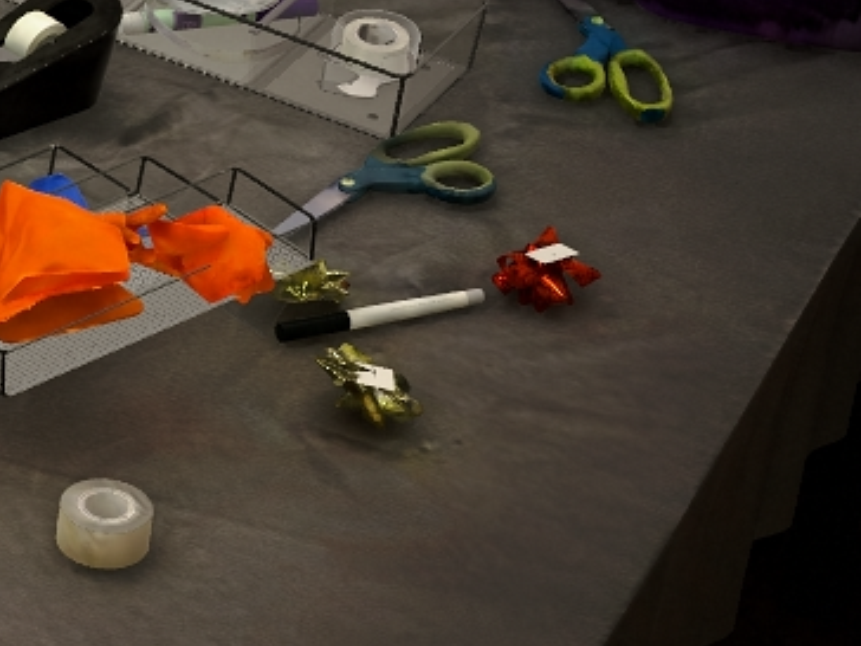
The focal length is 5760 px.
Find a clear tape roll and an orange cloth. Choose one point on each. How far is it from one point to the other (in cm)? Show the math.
Clear tape roll: pixel (107, 531), depth: about 328.2 cm
Orange cloth: pixel (67, 259), depth: about 330.9 cm
Offset across the image: about 15.7 cm
Depth offset = 330.9 - 328.2 = 2.7 cm
Distance = sqrt(offset across the image^2 + depth offset^2) = sqrt(15.7^2 + 2.7^2) = 15.9 cm
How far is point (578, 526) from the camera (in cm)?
336.8
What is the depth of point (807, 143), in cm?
374.5
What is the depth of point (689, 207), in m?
3.67
